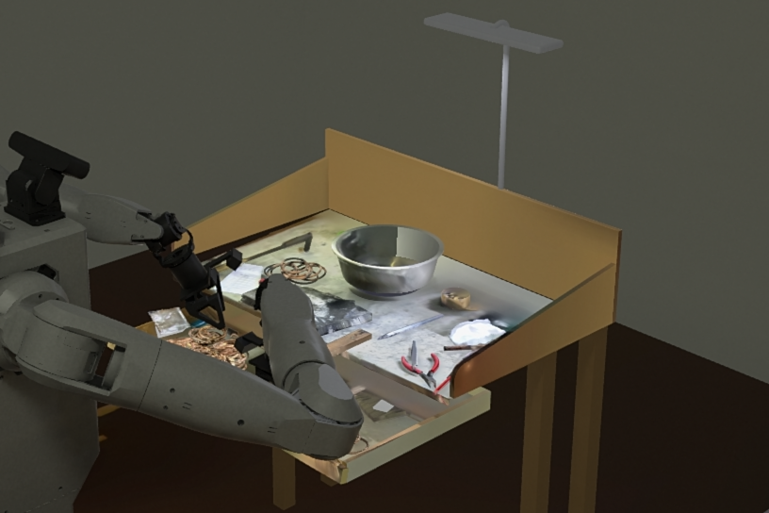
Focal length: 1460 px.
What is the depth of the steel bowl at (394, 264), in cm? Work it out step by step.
Actual span ≈ 20.6 cm
Edge pixels: (338, 260), (437, 260)
Apparent span = 437 − 338 = 99 px
Depth = focal length × actual span / apparent span = 1460 × 20.6 / 99 = 303.8 cm
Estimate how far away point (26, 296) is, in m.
2.223
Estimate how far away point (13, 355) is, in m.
2.234
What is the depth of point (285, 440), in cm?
221.0
